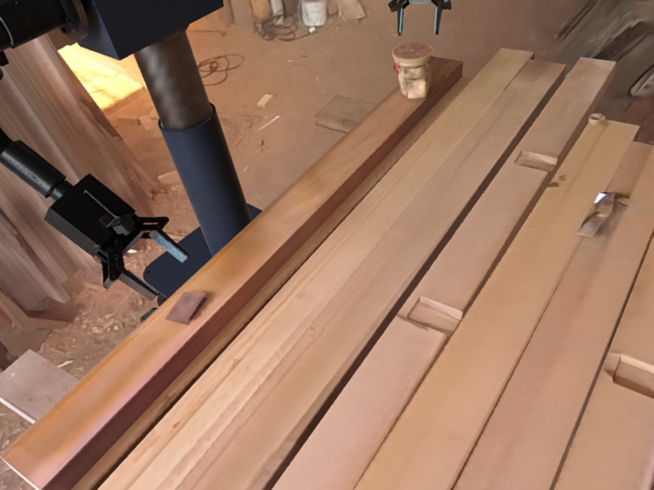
Prompt: i need the depth for the wooden plank at (227,292)
Measure in m. A rough figure will do. Reply in plain English.
Response: The z-distance from the camera to the wooden plank at (227,292) is 1.00 m.

Prompt: How far from the camera would you say the spot at pixel (593,156) is, in m? A rough figure will do. Reply in plain English.
Response: From where the picture was taken, the spot at pixel (593,156) is about 1.25 m away.

Prompt: Estimate the distance between the camera and the spot at pixel (640,339). Measure in m. A rough figure will do. Reply in plain English.
Response: Looking through the camera, the spot at pixel (640,339) is about 0.89 m away.

Prompt: Depth to the folded brown sandpaper at (182,316), please. Measure in m. A rough figure will do. Reply in plain English.
Response: By my estimate, the folded brown sandpaper at (182,316) is 0.96 m from the camera.

Prompt: What's the length of the vector from the folded brown sandpaper at (182,316) to the spot at pixel (376,382), in m? A rough figure will do. Reply in plain English.
Response: Straight-line distance, the folded brown sandpaper at (182,316) to the spot at pixel (376,382): 0.34 m.

Prompt: Work out how far the brown plank at (126,444) is from the camera's viewpoint. Measure in m. A rough figure will do. Reply in plain English.
Response: Measured from the camera, the brown plank at (126,444) is 0.85 m away.

Prompt: Tell me which of the spot at pixel (507,62) and the spot at pixel (71,445) is more distant from the lens. Reply in plain English.
Response: Between the spot at pixel (71,445) and the spot at pixel (507,62), the one that lies farther from the camera is the spot at pixel (507,62).

